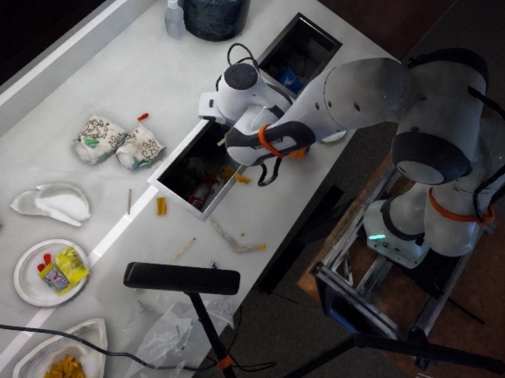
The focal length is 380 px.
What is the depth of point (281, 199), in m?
1.092
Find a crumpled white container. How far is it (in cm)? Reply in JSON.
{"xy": [62, 200], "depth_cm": 95.1}
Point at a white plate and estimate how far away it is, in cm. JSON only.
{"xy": [46, 294], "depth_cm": 88.1}
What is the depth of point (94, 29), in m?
1.011
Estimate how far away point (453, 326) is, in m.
1.154
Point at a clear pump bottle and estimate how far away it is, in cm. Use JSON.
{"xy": [179, 30], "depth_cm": 112.5}
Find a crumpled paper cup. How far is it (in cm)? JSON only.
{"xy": [147, 146], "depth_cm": 100.8}
